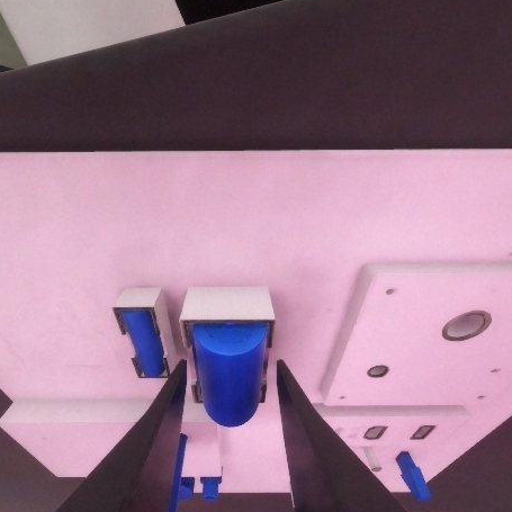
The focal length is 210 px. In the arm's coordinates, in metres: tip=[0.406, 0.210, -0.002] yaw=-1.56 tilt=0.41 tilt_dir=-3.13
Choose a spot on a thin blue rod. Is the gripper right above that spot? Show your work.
Thin blue rod: pixel (150, 341)
Spot straight below the gripper: (231, 331)
Error right in the image ~ -0.041 m
Error up in the image ~ 0.008 m, ignoring height (the point only appears below the landing spot because of the viewpoint)
Image right, in the arm's axes = (cos(yaw), sin(yaw)) = (cos(-1.56), sin(-1.56)) = (0.011, -1.000)
Image up, in the arm's axes = (-sin(yaw), cos(yaw)) = (1.000, 0.011)
Move = error right * image right + error up * image up = -0.041 * (0.011, -1.000) + 0.008 * (1.000, 0.011) = (0.008, 0.041) m
New position = tip + move = (0.406, 0.210) + (0.008, 0.041) = (0.414, 0.251) m
Length of the move = sqrt(0.008**2 + 0.041**2) = 0.042 m
Lined up (within 0.02 m)? 0.042 >= 0.02, so no
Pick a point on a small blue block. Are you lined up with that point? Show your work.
Small blue block: pixel (406, 465)
Spot straight below the gripper: (231, 331)
Error right in the image ~ 0.159 m
Error up in the image ~ -0.172 m
Image right, in the arm's axes = (cos(yaw), sin(yaw)) = (cos(-1.56), sin(-1.56)) = (0.011, -1.000)
Image up, in the arm's axes = (-sin(yaw), cos(yaw)) = (1.000, 0.011)
Move = error right * image right + error up * image up = 0.159 * (0.011, -1.000) + (-0.172) * (1.000, 0.011) = (-0.170, -0.161) m
New position = tip + move = (0.406, 0.210) + (-0.170, -0.161) = (0.236, 0.049) m
Length of the move = sqrt((-0.170)**2 + (-0.161)**2) = 0.234 m
Lined up (within 0.02 m)? 0.234 >= 0.02, so no
